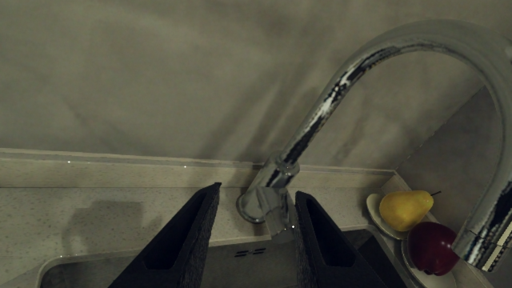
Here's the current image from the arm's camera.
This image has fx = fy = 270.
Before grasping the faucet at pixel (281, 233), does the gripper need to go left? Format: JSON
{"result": false}

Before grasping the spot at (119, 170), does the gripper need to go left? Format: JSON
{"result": true}

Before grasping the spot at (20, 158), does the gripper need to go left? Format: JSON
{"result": true}

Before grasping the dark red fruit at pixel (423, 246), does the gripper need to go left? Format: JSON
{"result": false}

